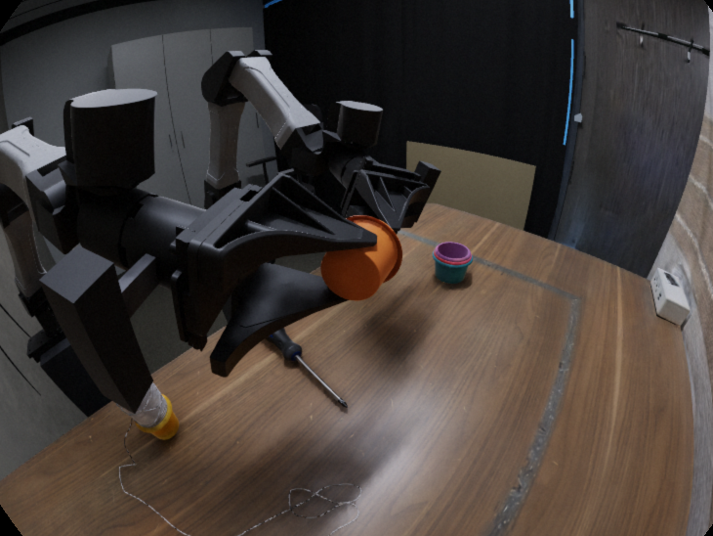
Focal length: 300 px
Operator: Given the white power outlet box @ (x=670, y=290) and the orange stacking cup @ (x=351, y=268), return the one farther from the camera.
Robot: the white power outlet box
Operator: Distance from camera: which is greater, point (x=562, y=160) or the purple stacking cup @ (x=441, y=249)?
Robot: point (x=562, y=160)
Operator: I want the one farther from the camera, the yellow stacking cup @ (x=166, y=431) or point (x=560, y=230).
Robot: point (x=560, y=230)
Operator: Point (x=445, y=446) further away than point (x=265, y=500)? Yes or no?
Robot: yes
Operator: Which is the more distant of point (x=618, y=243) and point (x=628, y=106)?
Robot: point (x=618, y=243)
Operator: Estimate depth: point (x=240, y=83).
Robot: 41.5 cm
